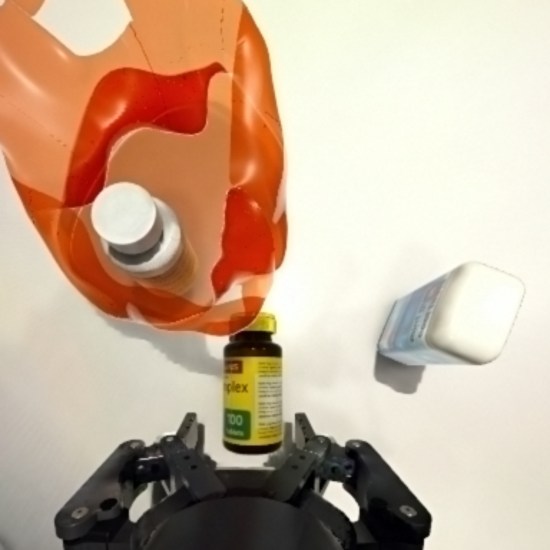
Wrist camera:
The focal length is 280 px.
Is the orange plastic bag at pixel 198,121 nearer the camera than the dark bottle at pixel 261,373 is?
No
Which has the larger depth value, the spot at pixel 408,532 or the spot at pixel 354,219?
The spot at pixel 354,219
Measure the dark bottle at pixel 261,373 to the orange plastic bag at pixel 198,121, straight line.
Roughly 20.9 centimeters
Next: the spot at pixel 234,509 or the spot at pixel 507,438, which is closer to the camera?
The spot at pixel 234,509
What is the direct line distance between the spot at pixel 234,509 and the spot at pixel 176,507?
Roughly 4.8 centimeters
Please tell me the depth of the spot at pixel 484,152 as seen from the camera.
Roughly 33.7 centimeters
